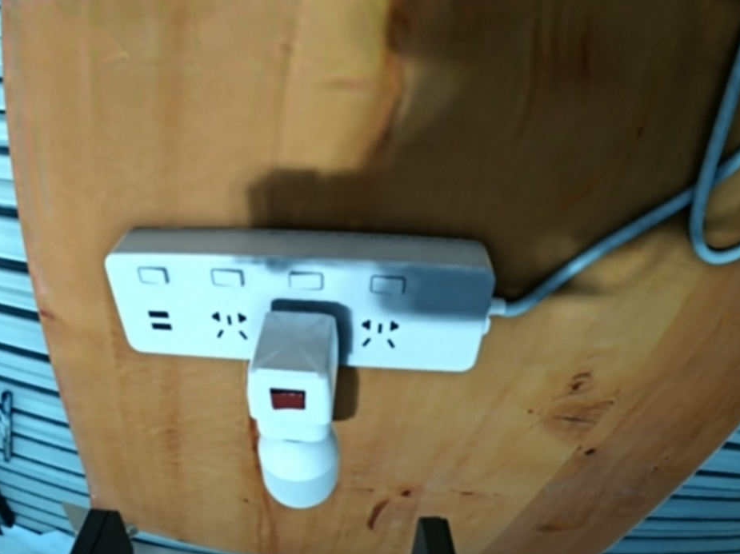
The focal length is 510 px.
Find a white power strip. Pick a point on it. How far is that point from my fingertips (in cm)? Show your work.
Where the fingertips would meet: at (268, 508), depth ≈ 13.8 cm
White power strip: at (162, 292), depth ≈ 26.9 cm
Forward = object depth - fingertip depth = 26.9 - 13.8 = 13.1 cm
Right of the fingertips ≈ -7.4 cm
Down from the fingertips ≈ -7.2 cm
Distance = √(forward² + right² + down²) = √(13.1² + (-7.4)² + (-7.2)²) = 16.7 cm
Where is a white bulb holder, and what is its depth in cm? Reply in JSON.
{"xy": [303, 386], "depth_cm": 22.6}
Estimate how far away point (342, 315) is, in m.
0.269
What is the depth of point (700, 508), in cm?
44.4
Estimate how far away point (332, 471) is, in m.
0.288
